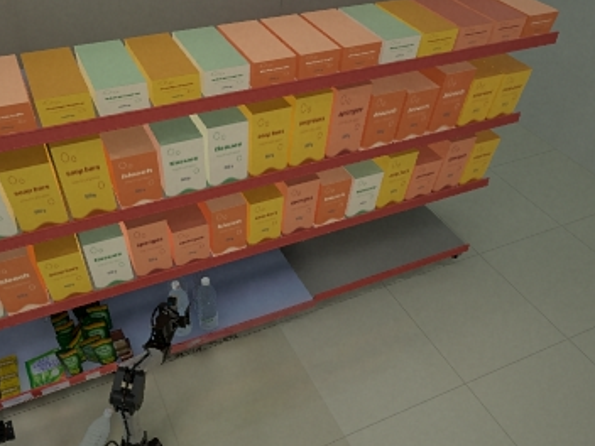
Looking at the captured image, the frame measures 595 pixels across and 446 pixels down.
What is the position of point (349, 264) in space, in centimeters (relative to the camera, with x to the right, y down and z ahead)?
(24.3, 21.6, 238.1)

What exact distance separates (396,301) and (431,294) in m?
0.191

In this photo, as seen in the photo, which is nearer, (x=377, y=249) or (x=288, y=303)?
(x=288, y=303)

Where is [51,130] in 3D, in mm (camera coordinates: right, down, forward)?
(-632, -229, 1231)

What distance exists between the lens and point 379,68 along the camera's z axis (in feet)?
5.378

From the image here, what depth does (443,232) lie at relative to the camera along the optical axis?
2.627 meters

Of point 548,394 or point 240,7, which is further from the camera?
point 548,394

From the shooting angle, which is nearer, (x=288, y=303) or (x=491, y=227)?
(x=288, y=303)

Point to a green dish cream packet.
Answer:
(51, 372)

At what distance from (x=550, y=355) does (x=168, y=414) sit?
1.695 metres

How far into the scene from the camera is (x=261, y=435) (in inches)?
69.84

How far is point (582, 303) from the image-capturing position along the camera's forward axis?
2478 mm

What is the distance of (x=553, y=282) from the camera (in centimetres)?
256.9

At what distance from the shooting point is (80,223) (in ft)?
4.694

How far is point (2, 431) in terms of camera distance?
1420mm

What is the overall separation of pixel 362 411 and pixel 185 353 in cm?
78.7

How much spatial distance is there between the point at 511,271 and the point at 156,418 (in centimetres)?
191.6

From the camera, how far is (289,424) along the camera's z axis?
1.820 m
